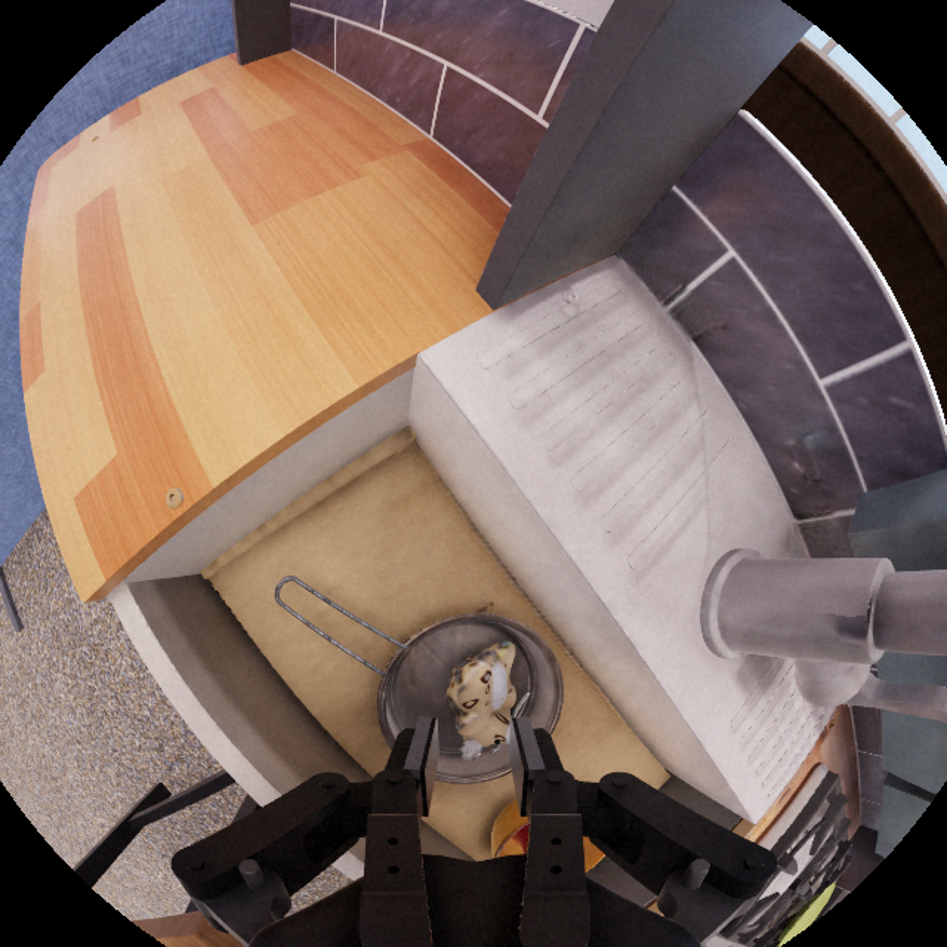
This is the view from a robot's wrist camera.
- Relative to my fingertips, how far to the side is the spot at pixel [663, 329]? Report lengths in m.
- 0.087 meters right
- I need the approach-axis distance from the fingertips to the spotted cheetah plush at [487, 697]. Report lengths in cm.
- 4.4 centimeters
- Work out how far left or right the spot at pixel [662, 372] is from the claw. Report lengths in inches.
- 3.2 inches right
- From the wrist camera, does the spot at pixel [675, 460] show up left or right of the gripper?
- Right
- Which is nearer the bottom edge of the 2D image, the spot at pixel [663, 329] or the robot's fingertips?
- The robot's fingertips
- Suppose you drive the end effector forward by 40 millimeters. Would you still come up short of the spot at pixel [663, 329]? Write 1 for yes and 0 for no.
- 0
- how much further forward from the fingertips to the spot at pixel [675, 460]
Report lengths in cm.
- 1.0 centimeters
